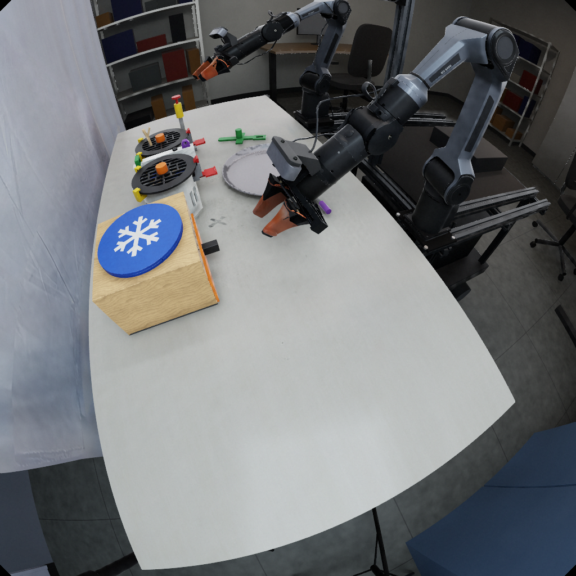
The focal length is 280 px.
How far does the cover located at (117, 253) sit from the grille located at (161, 186)?
1: 5.9 cm
2: 10.7 cm
3: 19.3 cm
3
Answer this for the image: the cabinet located at (144, 300) closer to the camera than the grille located at (161, 186)?
1: No
2: Yes
2
Is the camera more than 50 cm away from the cover located at (117, 253)?
1: No
2: Yes
1
which one is more distant point (424, 510) or point (323, 3)
1: point (424, 510)
2: point (323, 3)
1
Check whether point (493, 332) lies at a greater depth than point (117, 271).
1: Yes
2: No
1
How far into the scene is point (43, 413), counting from the camera?
1: 126.5 cm
2: 269.6 cm
3: 59.4 cm
4: 27.9 cm
4
Pick the nearer of point (435, 56) and point (521, 318).
1: point (435, 56)
2: point (521, 318)
1
How far would I have to move to get from point (117, 271) to the cabinet located at (144, 300) in a straight line?
1: 9.8 cm
2: 6.2 cm
3: 24.9 cm
4: 15.6 cm
2
